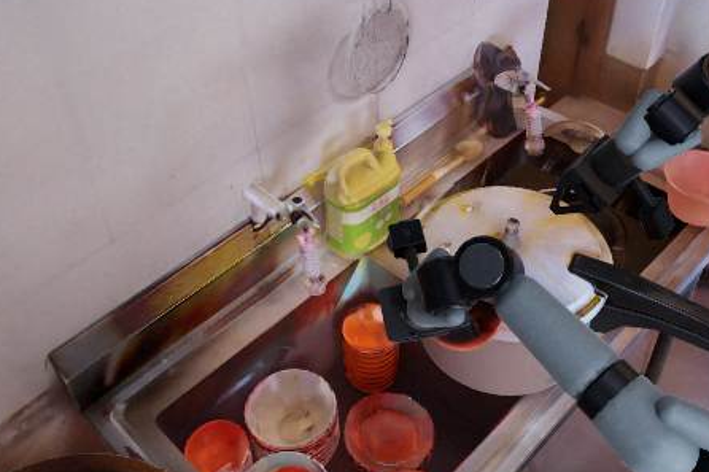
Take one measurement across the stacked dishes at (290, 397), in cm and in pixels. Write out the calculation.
Actual span ~ 14.4 cm
Opposite edges: (290, 368), (290, 449)
Span in pixels = 449 - 368 = 81 px
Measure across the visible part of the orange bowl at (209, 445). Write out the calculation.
Actual span ~ 9.9 cm
Opposite edges: (197, 427), (238, 468)
Span in pixels = sqrt((238 - 197)**2 + (468 - 427)**2) = 58 px
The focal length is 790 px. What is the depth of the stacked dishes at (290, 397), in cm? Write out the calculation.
Depth = focal length * actual span / span in pixels = 790 * 14.4 / 81 = 140.4 cm
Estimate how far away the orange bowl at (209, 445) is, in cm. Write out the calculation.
Depth = focal length * actual span / span in pixels = 790 * 9.9 / 58 = 134.8 cm
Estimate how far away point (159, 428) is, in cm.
131.9
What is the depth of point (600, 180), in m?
1.004
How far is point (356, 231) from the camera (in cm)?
147.8
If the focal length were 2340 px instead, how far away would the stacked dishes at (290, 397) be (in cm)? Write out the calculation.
Depth = focal length * actual span / span in pixels = 2340 * 14.4 / 81 = 416.0 cm
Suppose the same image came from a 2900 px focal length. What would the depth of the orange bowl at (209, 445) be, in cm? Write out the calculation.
Depth = focal length * actual span / span in pixels = 2900 * 9.9 / 58 = 495.0 cm
